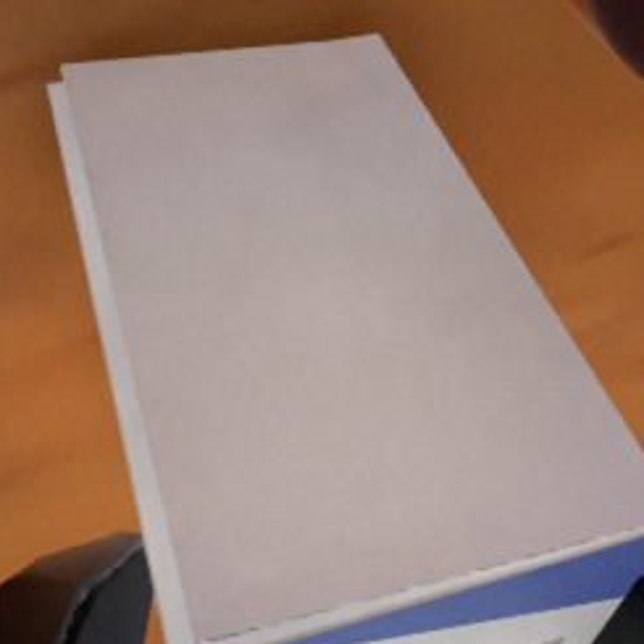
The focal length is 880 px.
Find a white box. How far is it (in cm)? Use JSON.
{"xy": [390, 500], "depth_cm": 7.8}
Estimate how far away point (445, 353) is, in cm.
9.0
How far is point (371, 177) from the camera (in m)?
0.106
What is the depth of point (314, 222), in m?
0.100
